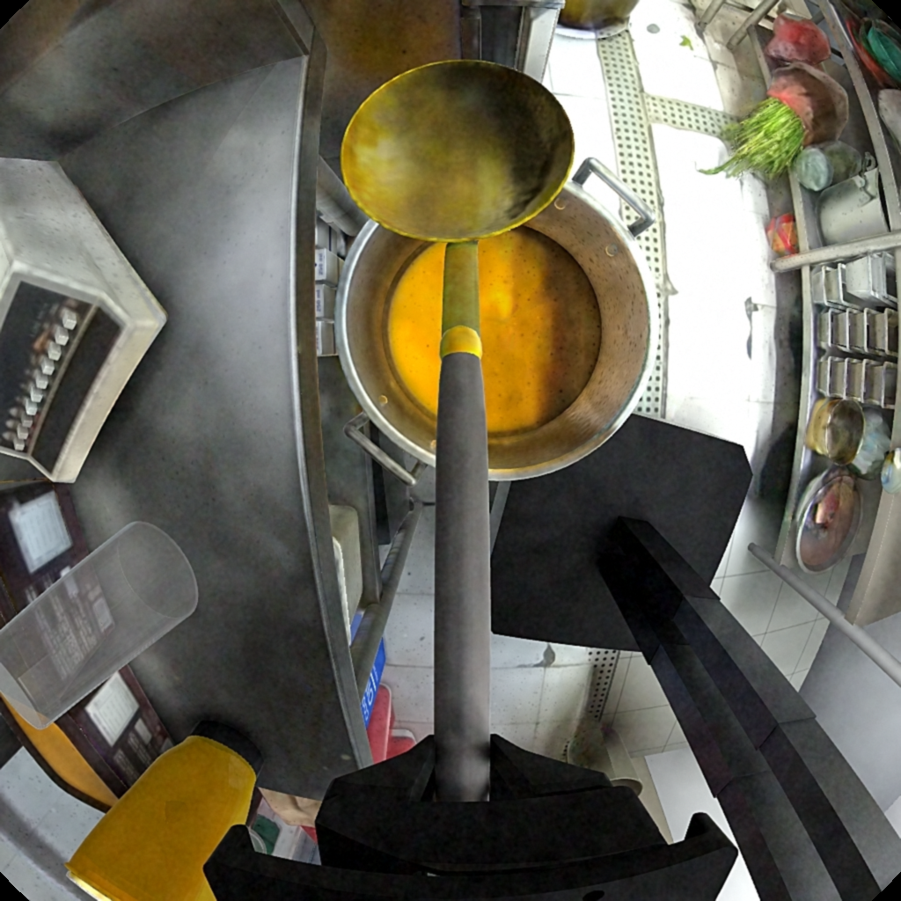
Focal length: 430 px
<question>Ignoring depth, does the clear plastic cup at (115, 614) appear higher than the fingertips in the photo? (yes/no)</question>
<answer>Yes.</answer>
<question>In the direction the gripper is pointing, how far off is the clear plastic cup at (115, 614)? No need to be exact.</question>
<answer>About 6 cm, forward only.</answer>
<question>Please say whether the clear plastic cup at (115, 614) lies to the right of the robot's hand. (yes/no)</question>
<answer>No.</answer>
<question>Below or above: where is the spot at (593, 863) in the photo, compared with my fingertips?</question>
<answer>The spot at (593, 863) appears below the fingertips in the photo.</answer>
